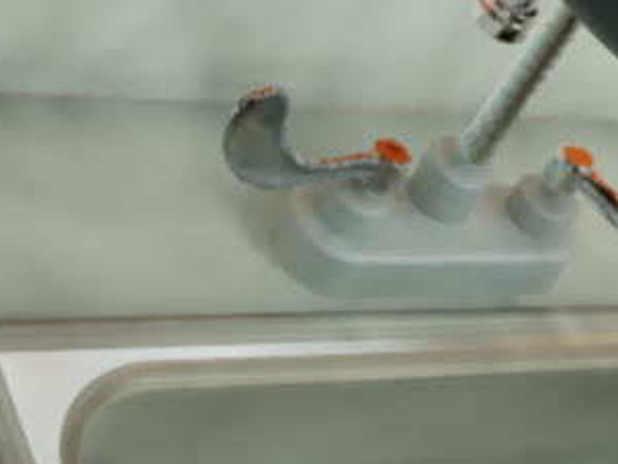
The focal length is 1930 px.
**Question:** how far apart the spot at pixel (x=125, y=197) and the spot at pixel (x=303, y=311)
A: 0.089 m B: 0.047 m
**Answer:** A

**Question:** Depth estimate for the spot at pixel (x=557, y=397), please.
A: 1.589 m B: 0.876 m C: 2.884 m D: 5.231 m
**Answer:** B

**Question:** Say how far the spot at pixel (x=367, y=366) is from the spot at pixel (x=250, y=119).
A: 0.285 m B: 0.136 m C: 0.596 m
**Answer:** B

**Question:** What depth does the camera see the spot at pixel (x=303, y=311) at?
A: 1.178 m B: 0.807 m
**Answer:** B

